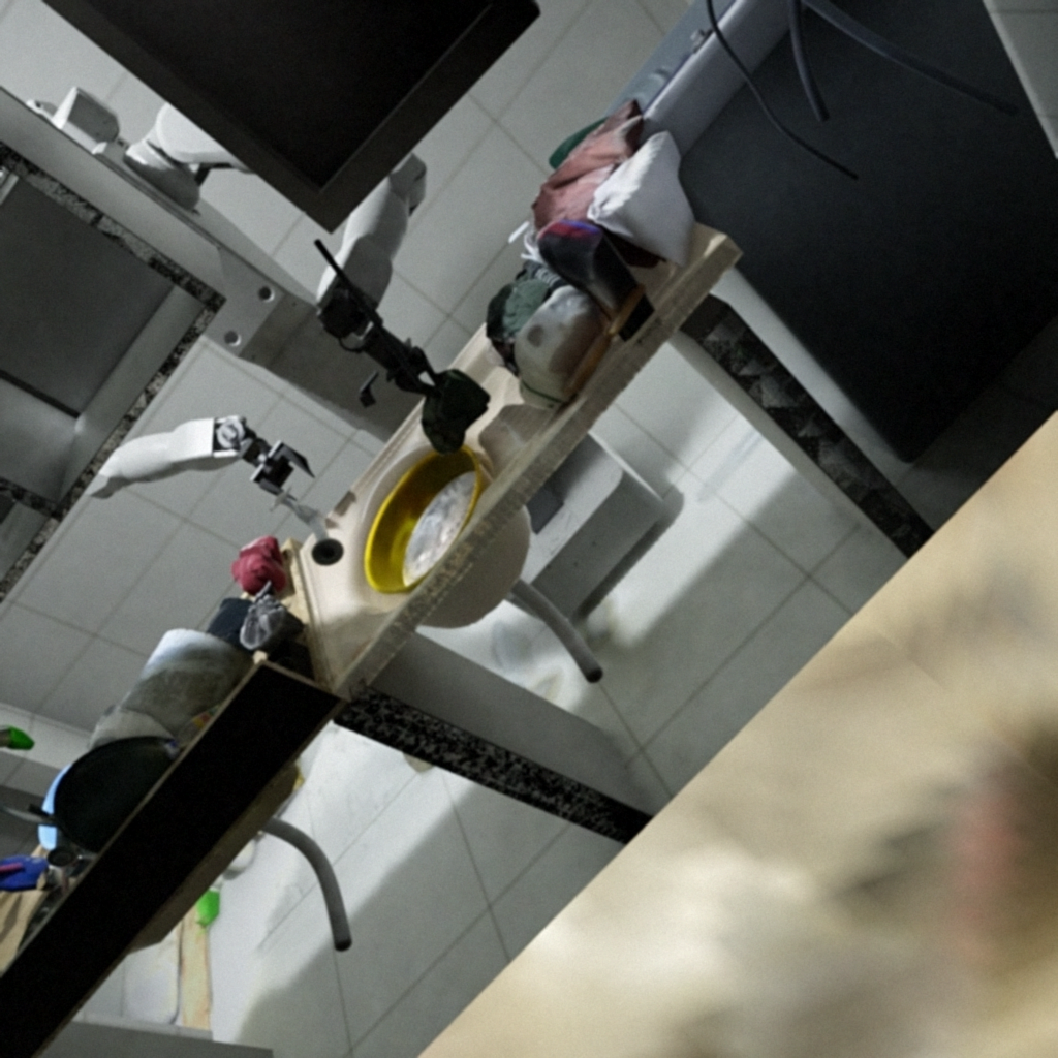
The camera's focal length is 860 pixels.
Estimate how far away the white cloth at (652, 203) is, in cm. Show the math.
True span ≈ 16.0 cm
Endpoints: (633, 243), (678, 153)
Span in pixels = √((678 - 633)² + (243 - 153)²) = 101 px
Depth = focal length × true span / span in pixels = 860 × 16.0 / 101 = 136.2 cm
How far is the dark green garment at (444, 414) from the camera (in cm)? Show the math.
True span ≈ 13.5 cm
Endpoints: (427, 438), (471, 378)
Span in pixels = √((471 - 427)² + (438 - 378)²) = 74 px
Depth = focal length × true span / span in pixels = 860 × 13.5 / 74 = 156.9 cm
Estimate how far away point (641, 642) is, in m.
2.31
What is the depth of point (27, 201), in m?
1.26
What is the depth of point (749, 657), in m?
2.04
